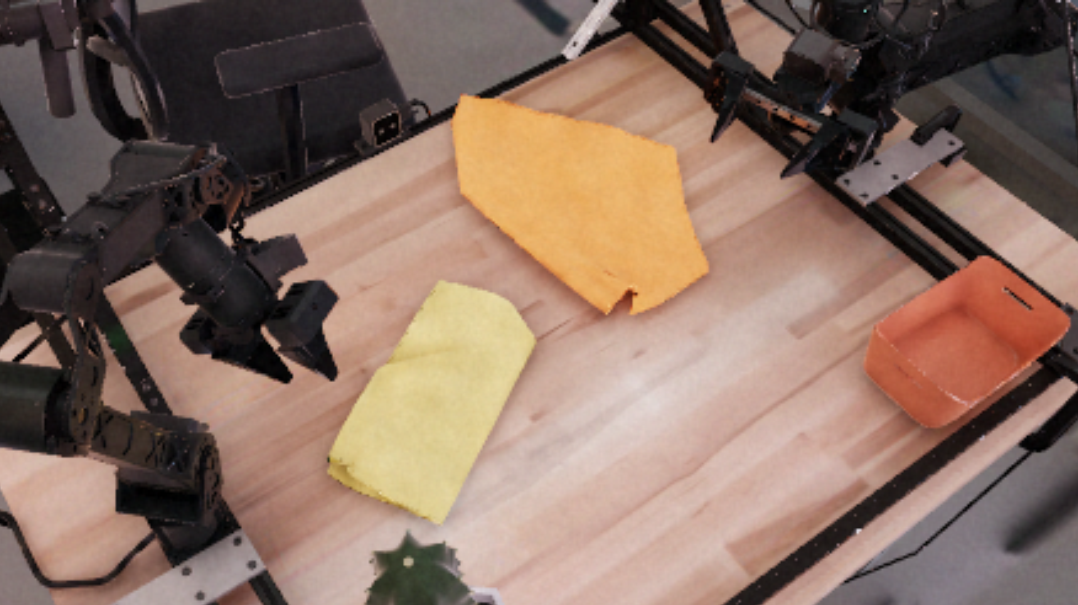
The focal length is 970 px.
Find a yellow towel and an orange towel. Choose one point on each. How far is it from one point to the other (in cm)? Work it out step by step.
Yellow towel: pixel (454, 352), depth ≈ 108.6 cm
Orange towel: pixel (596, 237), depth ≈ 119.0 cm
Gap in the image plane ≈ 22.5 cm
Depth gap = 119.0 − 108.6 = 10.4 cm
Total distance = √(gap in the image plane² + depth gap²) = √(22.5² + 10.4²) = 24.8 cm
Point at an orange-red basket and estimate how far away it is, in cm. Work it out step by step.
Location: (980, 343)
Opposite edges: (886, 392), (1033, 287)
Size in pixels = √((1033 − 886)² + (392 − 287)²) = 181 px
True size ≈ 19.7 cm
Distance from the camera = focal length × true size / size in pixels = 970 × 19.7 / 181 = 105.6 cm
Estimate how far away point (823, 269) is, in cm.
117.3
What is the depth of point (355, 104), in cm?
181.8
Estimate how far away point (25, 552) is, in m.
0.966
